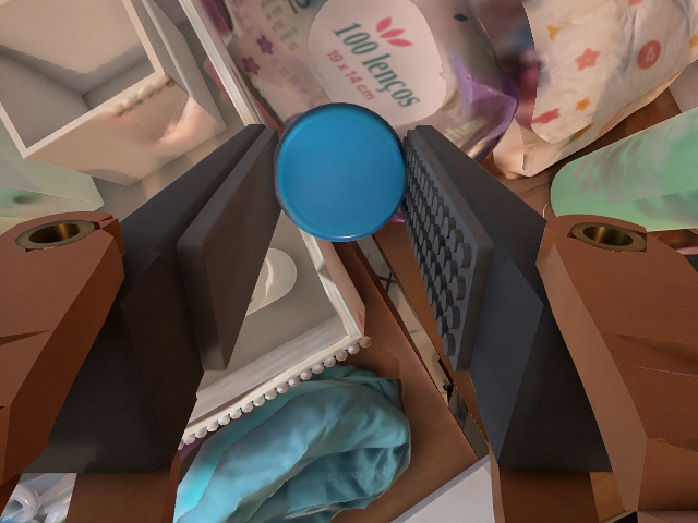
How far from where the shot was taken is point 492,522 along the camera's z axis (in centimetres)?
28.1

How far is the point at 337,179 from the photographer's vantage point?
96 millimetres

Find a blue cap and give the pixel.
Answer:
(333,197)

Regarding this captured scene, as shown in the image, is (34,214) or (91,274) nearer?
(91,274)

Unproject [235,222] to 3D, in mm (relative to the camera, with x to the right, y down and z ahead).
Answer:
(-17, -6, 62)

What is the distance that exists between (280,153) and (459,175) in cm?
4.5

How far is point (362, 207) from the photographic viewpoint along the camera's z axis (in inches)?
3.81

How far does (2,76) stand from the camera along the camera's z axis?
21.3 centimetres

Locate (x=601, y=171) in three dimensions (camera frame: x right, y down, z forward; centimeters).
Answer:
(14.5, -5.2, 23.8)

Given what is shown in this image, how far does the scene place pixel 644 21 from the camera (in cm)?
22.0

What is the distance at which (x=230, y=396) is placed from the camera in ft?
0.642

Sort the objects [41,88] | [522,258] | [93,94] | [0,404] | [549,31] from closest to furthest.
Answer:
[0,404] < [522,258] < [549,31] < [41,88] < [93,94]

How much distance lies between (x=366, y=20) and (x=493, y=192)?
0.242 m

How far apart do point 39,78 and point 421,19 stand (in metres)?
0.229

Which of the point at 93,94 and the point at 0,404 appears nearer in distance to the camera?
the point at 0,404

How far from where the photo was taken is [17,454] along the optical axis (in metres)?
0.020

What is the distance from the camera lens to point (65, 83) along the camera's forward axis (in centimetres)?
26.8

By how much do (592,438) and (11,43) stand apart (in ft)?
0.994
